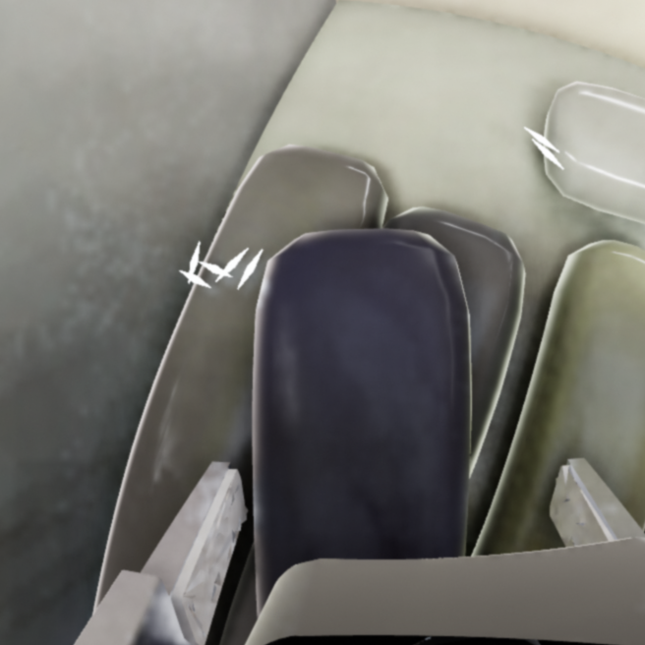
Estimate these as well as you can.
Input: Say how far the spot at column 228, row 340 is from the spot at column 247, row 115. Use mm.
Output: About 100 millimeters
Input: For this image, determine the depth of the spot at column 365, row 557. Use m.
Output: About 0.084 meters
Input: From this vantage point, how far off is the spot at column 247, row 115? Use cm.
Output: About 17.4 centimeters
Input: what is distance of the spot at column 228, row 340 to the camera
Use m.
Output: About 0.132 meters
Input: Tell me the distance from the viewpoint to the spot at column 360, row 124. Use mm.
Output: About 174 millimeters
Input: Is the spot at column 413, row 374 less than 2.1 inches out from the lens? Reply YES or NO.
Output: NO
